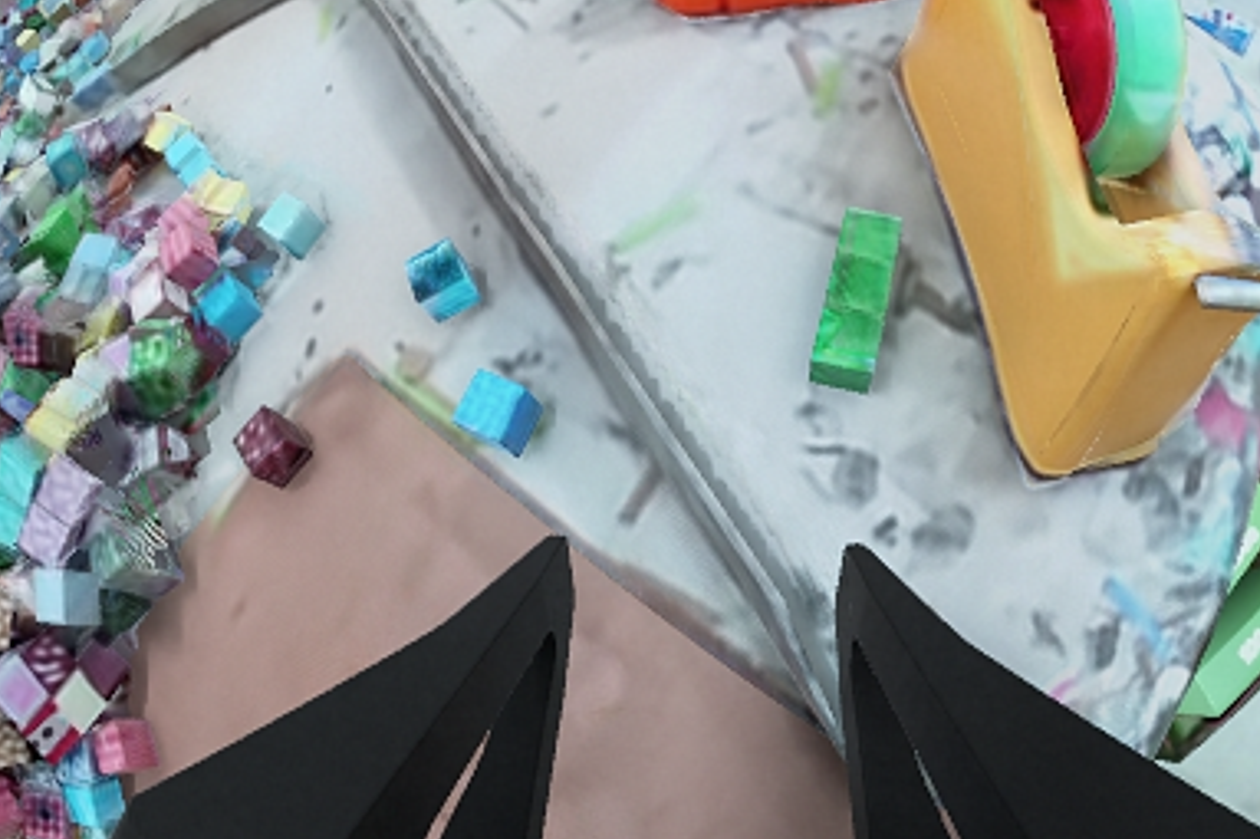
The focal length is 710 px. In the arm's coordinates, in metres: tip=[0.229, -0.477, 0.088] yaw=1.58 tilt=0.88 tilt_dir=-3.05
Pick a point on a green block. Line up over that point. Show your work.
Green block: at (860, 340)
Where the gripper would land: (743, 610)
Gap right in the picture ≈ 0.037 m
Gap up in the picture ≈ 0.082 m
Picture right, in the arm's axes = (cos(yaw), sin(yaw)) = (cos(1.58), sin(1.58)) = (-0.009, 1.000)
Picture up, in the arm's axes = (-sin(yaw), cos(yaw)) = (-1.000, -0.009)
Move = gap right · picture right + gap up · picture up = 0.037 · (-0.009, 1.000) + 0.082 · (-1.000, -0.009) = (-0.082, 0.036) m
Goal = tip + move = (0.229, -0.477) + (-0.082, 0.036) = (0.147, -0.441) m
Distance to move = √((-0.082)² + 0.036²) = 0.090 m
Lined up before moving (within 0.02 m)? 0.090 ≥ 0.02, so no
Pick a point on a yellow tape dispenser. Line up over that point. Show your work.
Yellow tape dispenser: at (1014, 129)
Where the gripper would land: (743, 610)
Gap right in the picture ≈ 0.087 m
Gap up in the picture ≈ 0.134 m
Picture right, in the arm's axes = (cos(yaw), sin(yaw)) = (cos(1.58), sin(1.58)) = (-0.009, 1.000)
Picture up, in the arm's axes = (-sin(yaw), cos(yaw)) = (-1.000, -0.009)
Move = gap right · picture right + gap up · picture up = 0.087 · (-0.009, 1.000) + 0.134 · (-1.000, -0.009) = (-0.135, 0.086) m
Goal = tip + move = (0.229, -0.477) + (-0.135, 0.086) = (0.094, -0.391) m
Distance to move = √((-0.135)² + 0.086²) = 0.160 m
Lined up before moving (within 0.02 m)? 0.160 ≥ 0.02, so no
